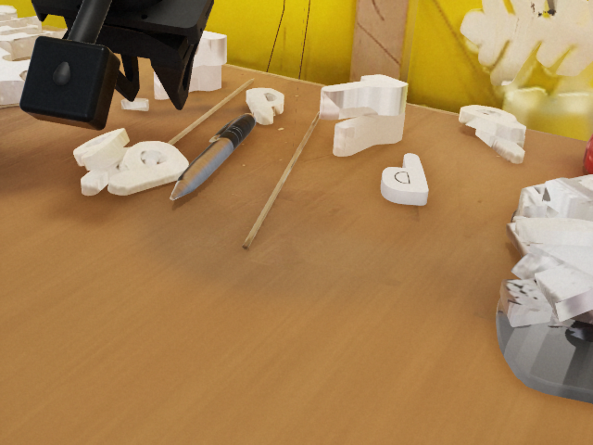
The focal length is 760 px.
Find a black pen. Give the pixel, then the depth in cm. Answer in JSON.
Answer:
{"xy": [193, 173], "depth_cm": 47.4}

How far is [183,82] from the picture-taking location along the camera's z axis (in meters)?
0.522

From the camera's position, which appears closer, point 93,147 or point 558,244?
point 558,244

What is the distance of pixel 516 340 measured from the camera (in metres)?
0.349

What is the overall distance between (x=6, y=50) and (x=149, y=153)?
28.7 centimetres

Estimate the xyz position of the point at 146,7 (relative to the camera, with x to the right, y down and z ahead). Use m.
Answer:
(-0.086, -0.124, 0.440)

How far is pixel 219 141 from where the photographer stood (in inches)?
20.41

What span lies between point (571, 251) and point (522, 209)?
6.4cm

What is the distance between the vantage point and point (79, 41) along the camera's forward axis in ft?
1.318

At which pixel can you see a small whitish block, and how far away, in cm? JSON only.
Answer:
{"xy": [143, 106], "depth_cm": 60.2}

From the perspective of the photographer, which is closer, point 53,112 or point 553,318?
point 553,318

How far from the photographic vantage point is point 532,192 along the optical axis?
46.2 cm

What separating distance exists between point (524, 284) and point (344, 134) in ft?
0.656

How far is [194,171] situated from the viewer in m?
0.476

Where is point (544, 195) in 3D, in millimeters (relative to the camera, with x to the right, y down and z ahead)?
(146, -16, 448)

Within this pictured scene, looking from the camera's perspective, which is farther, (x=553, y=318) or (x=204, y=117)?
(x=204, y=117)

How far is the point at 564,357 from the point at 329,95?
26.8 centimetres

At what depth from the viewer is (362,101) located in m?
0.554

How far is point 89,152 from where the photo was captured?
0.488 metres
